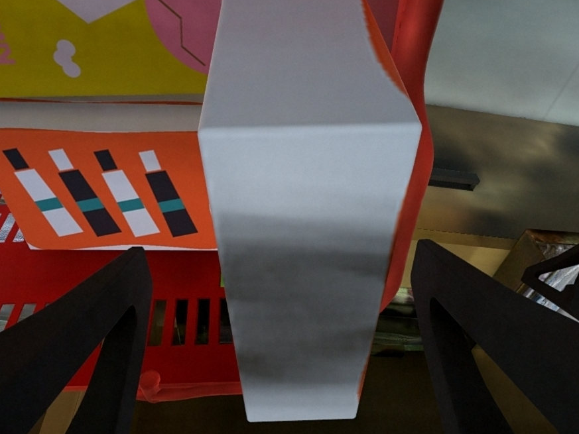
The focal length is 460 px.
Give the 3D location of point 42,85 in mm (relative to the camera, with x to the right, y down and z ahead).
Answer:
(-157, -84, 289)

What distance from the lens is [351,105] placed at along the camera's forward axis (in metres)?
0.075

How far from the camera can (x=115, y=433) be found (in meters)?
0.093

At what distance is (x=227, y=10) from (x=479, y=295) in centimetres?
8.2

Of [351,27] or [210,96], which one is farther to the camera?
[351,27]

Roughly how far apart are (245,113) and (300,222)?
0.023 metres

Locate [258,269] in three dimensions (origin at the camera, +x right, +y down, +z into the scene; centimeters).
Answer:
(-0.6, 1.1, 9.3)

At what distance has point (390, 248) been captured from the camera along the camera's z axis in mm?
90

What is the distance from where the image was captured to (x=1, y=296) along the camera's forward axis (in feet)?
1.165

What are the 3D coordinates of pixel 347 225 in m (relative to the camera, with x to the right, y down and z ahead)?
(0.011, 0.002, 0.085)

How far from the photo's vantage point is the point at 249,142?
0.072 meters

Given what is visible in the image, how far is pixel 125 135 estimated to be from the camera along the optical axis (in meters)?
0.285

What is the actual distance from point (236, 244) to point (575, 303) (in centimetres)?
33.9

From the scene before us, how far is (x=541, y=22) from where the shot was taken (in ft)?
2.961

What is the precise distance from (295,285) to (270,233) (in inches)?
0.66

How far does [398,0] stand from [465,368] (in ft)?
0.352

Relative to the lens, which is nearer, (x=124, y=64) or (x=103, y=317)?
(x=103, y=317)

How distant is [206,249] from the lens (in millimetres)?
363

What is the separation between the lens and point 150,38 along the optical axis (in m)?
0.271

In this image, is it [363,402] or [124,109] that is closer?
[124,109]

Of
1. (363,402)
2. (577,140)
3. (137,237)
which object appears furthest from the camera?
(577,140)

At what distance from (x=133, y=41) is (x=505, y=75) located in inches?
36.08

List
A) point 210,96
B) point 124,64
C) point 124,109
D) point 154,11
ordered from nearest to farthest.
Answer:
point 210,96 → point 154,11 → point 124,64 → point 124,109
